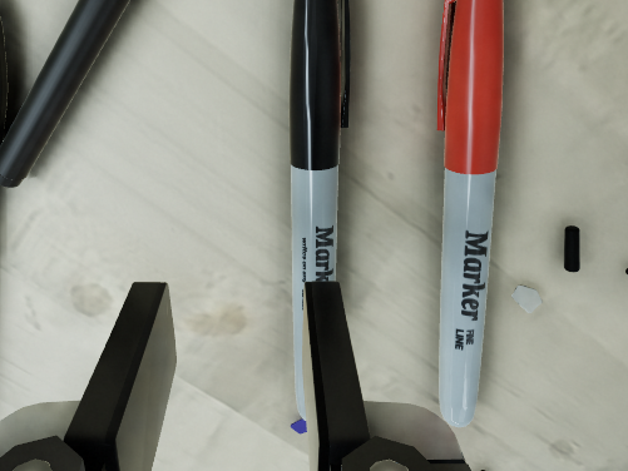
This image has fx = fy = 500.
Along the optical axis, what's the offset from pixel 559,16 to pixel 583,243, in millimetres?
30 mm, approximately.
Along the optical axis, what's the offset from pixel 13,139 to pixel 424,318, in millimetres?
43 mm, approximately.
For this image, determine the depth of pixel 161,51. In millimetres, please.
Its depth is about 119 mm.
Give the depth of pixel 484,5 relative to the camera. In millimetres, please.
107 mm.
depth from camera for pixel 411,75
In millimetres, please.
125 mm or so.
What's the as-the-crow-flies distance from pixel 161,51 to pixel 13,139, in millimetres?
About 43 mm apart.
